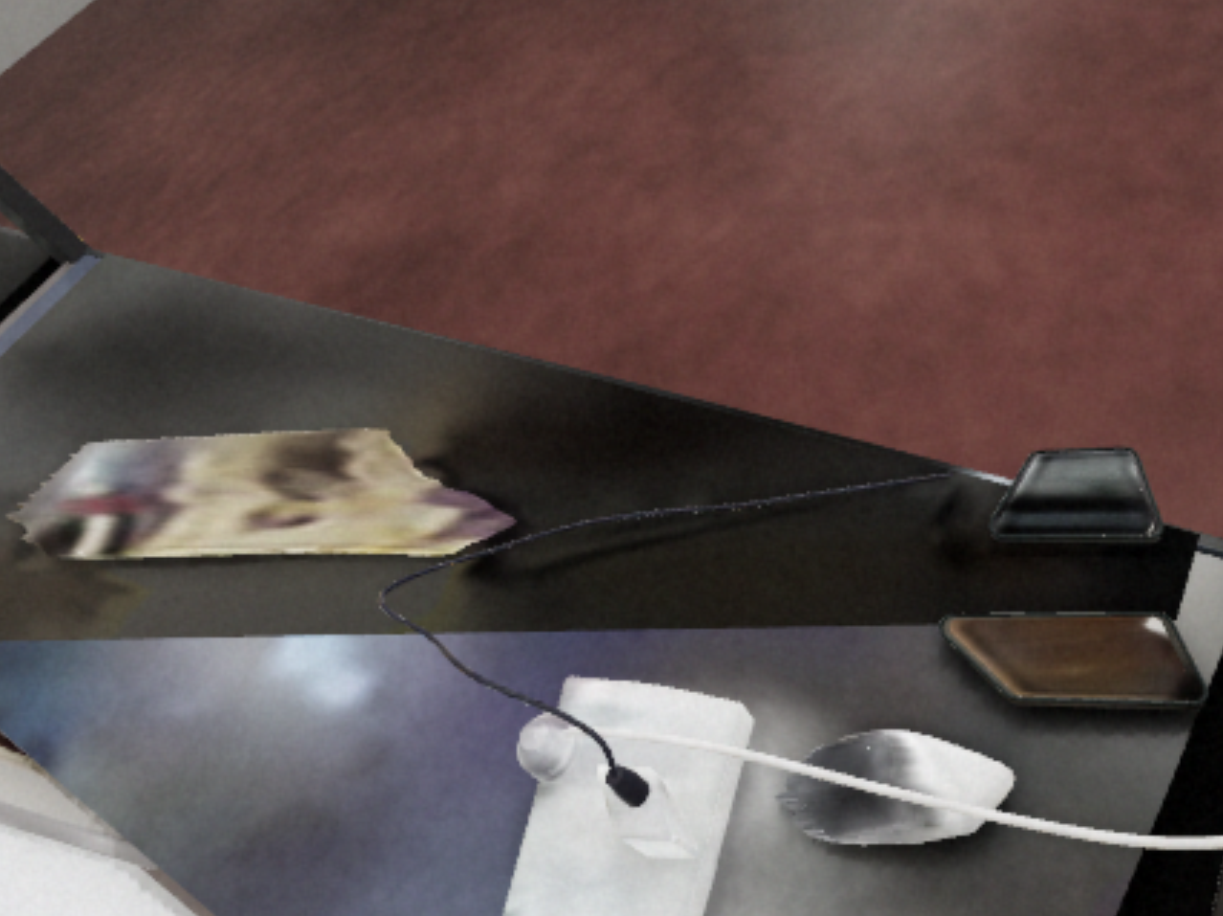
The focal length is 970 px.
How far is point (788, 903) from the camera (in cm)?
49.2
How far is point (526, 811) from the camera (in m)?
0.56
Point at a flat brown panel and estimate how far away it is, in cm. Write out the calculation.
Position in the image: (1072, 653)
Edges: (959, 654), (1193, 662)
Apparent size = sqrt((1193 - 959)^2 + (662 - 654)^2) = 234 px
Actual size: about 11.6 cm
Depth = focal length * actual size / apparent size = 970 * 11.6 / 234 = 48.1 cm
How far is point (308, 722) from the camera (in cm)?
65.0
